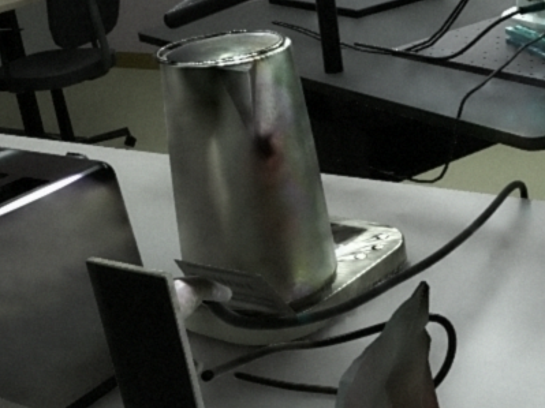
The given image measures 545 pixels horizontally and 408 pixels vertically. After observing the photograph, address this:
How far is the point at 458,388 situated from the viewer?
775 millimetres

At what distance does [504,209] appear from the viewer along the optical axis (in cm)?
108.8

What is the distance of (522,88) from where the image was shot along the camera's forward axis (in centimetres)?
143.1

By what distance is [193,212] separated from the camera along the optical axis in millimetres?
877

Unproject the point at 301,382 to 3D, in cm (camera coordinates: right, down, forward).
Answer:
(2.4, 14.7, 81.8)

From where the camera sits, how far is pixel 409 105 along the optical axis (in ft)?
4.698

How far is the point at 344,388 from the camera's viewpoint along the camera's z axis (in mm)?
475

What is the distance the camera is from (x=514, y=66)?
1.494 metres

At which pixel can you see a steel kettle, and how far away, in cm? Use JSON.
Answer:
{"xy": [257, 172], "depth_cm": 84.7}

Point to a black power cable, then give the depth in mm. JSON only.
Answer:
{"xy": [436, 257], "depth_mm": 857}

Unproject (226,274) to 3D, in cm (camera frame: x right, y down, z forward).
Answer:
(-2.9, 4.6, 64.7)

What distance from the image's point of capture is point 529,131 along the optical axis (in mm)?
1258
